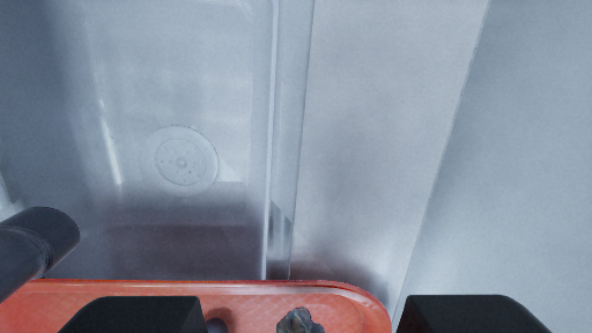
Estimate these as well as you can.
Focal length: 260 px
the surface at <557, 24> camera distance	140 mm.
est. distance the surface at <65, 315> to the surface at <457, 67>	298 mm.
3D dist the surface at <163, 8> to the surface at <557, 24>	233 mm.
farther target (the surface at <457, 67>, the surface at <65, 315>)	The surface at <65, 315>.
depth to the surface at <29, 195>	162 mm.
Euclidean the surface at <340, 190>–the surface at <29, 195>	193 mm.
the surface at <340, 190> depth value	166 mm.
